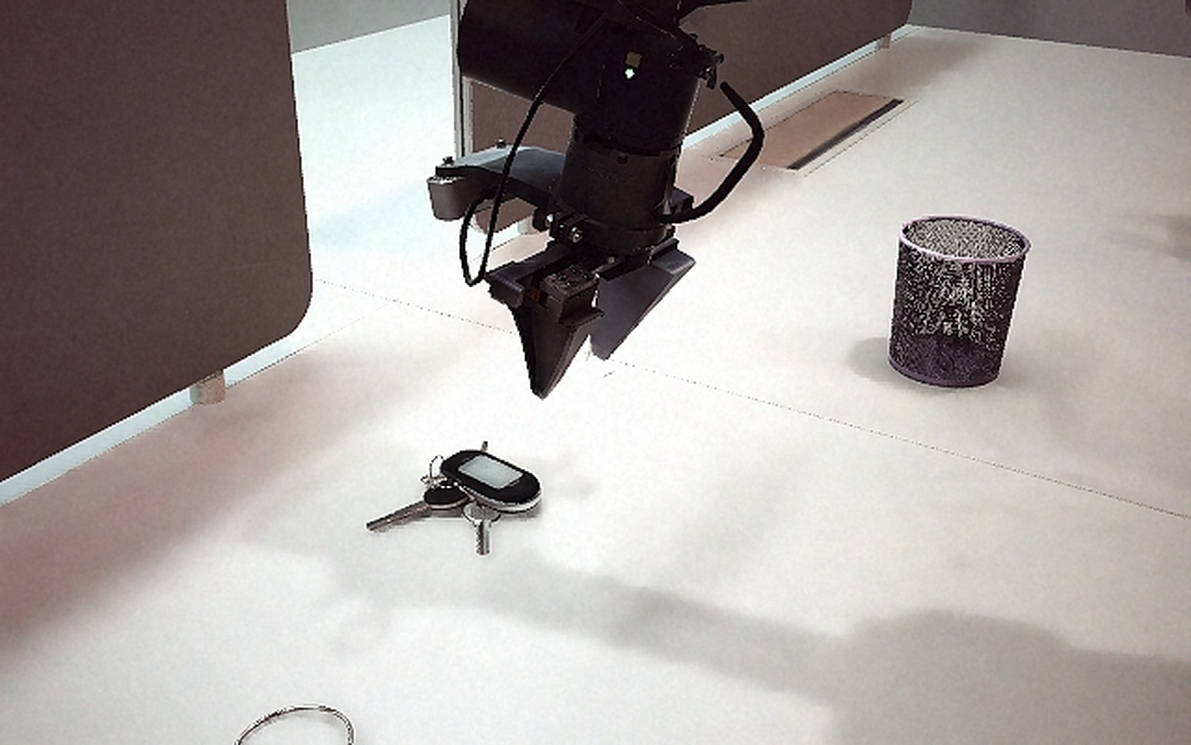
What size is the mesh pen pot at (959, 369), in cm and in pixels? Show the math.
Real size ≈ 13.0 cm
Edge pixels: (949, 387), (966, 216)
Size in the image = √((966 − 949)² + (387 − 216)²) = 172 px
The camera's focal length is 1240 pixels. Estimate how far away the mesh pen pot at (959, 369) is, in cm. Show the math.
Distance from the camera = focal length × real size ÷ size in the image = 1240 × 13.0 ÷ 172 = 93.7 cm
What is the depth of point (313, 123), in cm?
147.3
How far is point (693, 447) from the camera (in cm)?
79.6
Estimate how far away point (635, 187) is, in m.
0.613
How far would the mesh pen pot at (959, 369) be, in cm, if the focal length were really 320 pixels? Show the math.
Distance from the camera = focal length × real size ÷ size in the image = 320 × 13.0 ÷ 172 = 24.2 cm
